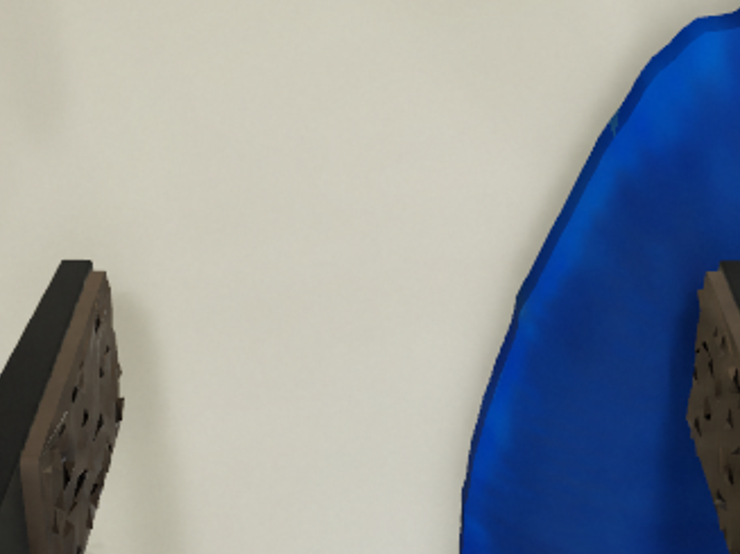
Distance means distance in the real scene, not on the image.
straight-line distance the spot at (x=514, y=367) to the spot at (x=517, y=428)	1.2 cm.
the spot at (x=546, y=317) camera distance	23.0 cm.
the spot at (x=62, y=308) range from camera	19.0 cm.
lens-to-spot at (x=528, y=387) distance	23.8 cm.
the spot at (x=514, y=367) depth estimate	23.8 cm.
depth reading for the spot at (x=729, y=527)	18.4 cm.
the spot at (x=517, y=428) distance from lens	24.3 cm.
